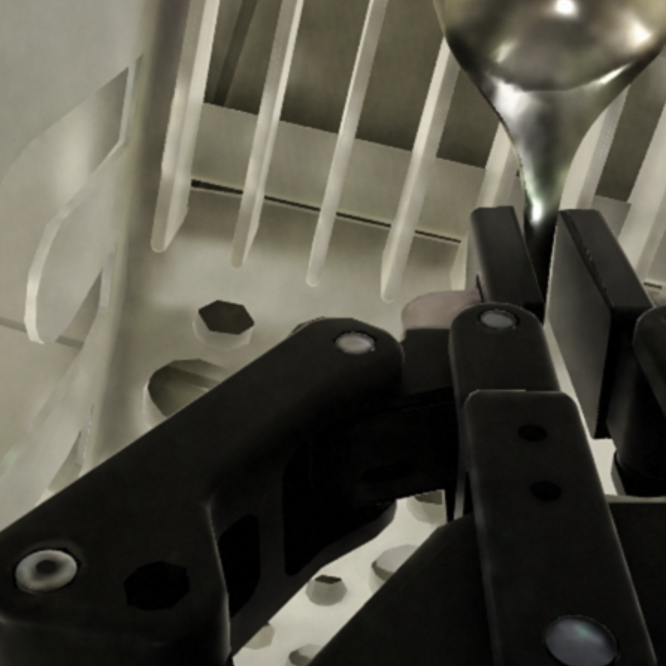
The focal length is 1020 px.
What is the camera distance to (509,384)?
0.380ft

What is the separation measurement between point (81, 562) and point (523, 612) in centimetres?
3.9

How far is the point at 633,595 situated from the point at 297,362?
5.0cm

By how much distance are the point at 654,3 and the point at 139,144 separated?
0.339 ft

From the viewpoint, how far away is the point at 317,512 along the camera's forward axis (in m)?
0.13

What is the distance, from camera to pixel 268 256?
219 mm

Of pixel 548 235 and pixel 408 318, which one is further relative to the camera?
pixel 548 235

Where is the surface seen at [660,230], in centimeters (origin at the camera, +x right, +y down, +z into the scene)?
(6.0, -1.9, 18.6)

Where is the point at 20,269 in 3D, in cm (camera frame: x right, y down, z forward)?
(-7.2, -1.5, 23.6)

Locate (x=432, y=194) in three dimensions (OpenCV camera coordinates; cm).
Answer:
(2.0, -2.7, 20.2)

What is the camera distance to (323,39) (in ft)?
0.69

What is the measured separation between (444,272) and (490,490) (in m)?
0.13

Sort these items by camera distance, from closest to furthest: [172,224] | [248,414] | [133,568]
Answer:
[133,568]
[248,414]
[172,224]

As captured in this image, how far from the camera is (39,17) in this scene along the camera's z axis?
5.22 inches

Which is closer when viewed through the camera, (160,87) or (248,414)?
(248,414)

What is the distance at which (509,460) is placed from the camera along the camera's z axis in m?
0.10

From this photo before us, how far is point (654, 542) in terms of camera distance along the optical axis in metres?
0.10

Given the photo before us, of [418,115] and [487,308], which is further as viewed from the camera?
[418,115]

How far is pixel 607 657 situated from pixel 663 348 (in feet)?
0.18

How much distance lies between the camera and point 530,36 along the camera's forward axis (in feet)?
0.51

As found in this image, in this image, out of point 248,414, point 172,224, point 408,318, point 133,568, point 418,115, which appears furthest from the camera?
point 418,115

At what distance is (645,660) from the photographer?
3.01 inches

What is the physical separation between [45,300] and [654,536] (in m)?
0.10
